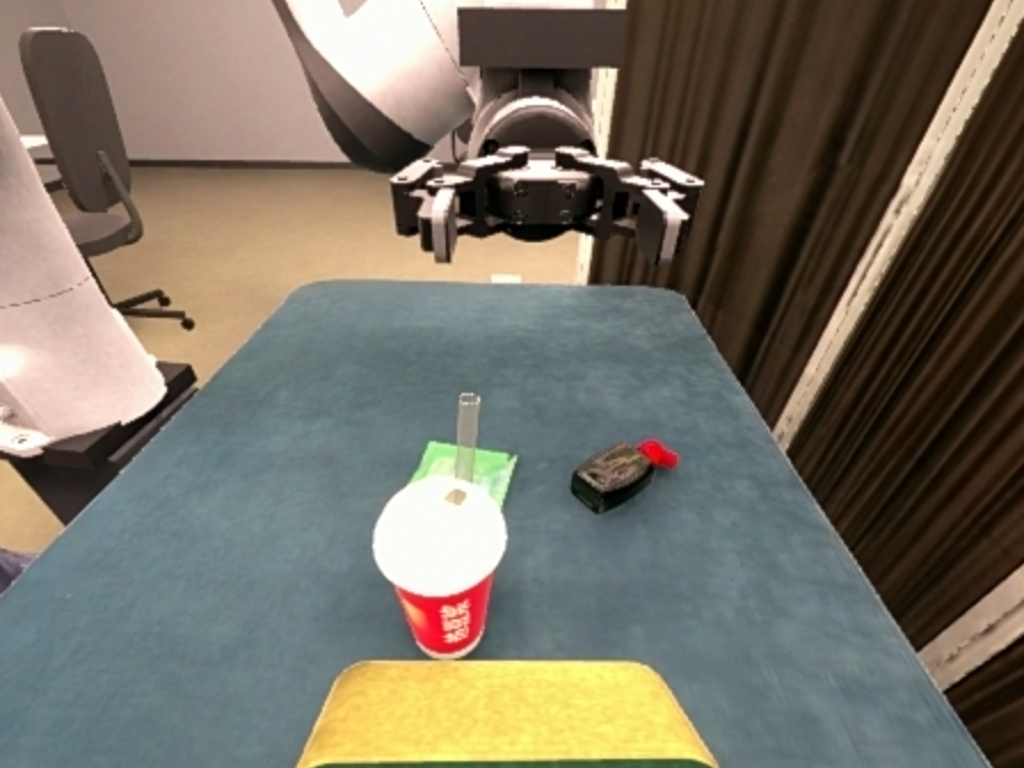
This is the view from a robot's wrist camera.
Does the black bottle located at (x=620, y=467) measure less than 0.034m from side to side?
no
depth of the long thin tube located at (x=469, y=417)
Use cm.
26.1cm, roughly.
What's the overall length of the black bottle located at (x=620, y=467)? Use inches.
It's 3.1in long.
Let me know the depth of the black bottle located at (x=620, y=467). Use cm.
About 44.9cm from the camera.
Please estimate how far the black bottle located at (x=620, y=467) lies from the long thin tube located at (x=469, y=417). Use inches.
Approximately 9.2in.
